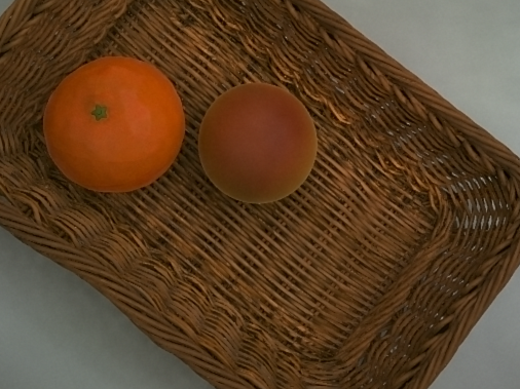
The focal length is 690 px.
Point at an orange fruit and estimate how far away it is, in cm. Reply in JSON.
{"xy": [86, 138], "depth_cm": 34.7}
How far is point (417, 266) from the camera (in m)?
0.410
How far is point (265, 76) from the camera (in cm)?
42.0
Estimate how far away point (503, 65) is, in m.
0.455
